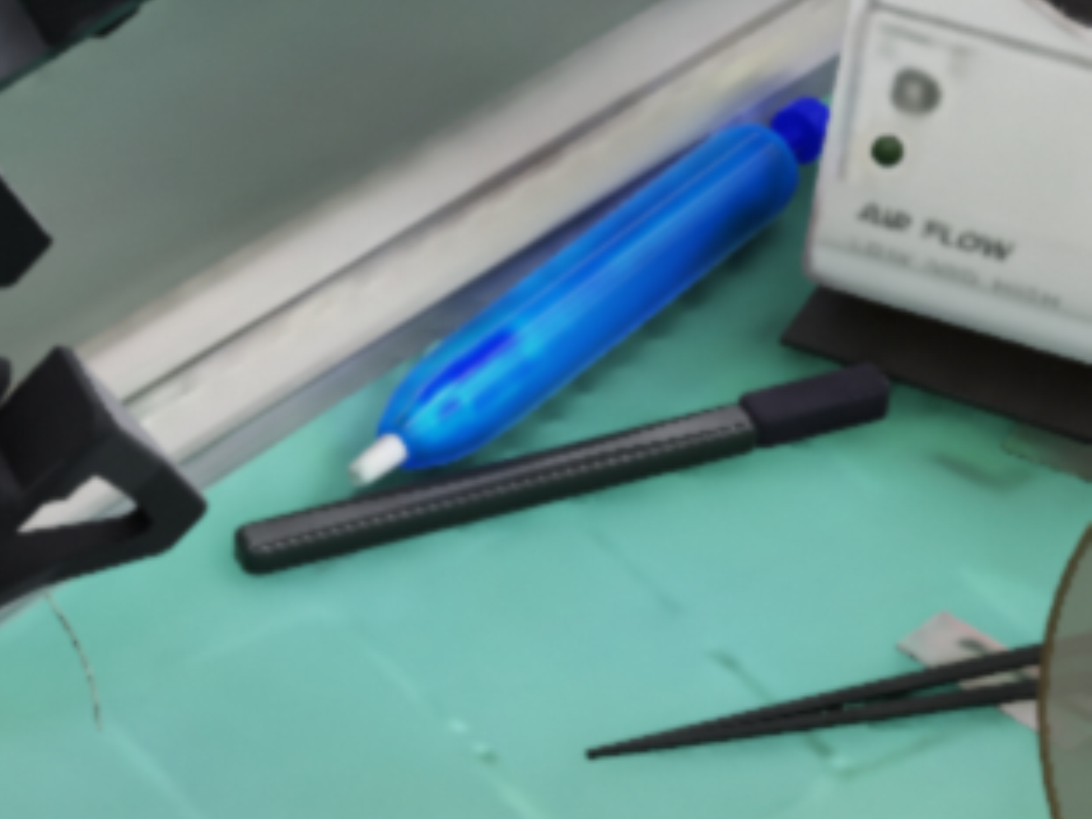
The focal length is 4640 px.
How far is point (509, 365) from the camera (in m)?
1.12
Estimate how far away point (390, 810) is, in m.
1.03
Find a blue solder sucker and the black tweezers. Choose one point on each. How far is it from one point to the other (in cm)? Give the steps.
Blue solder sucker: at (761, 176), depth ≈ 118.3 cm
Black tweezers: at (733, 726), depth ≈ 104.6 cm
Gap across the image ≈ 13.0 cm
Depth gap = 118.3 - 104.6 = 13.7 cm
Straight-line distance = √(gap across the image² + depth gap²) = √(13.0² + 13.7²) = 18.9 cm
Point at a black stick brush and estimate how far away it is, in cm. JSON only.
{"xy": [663, 446], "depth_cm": 111.8}
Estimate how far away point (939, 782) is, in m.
1.04
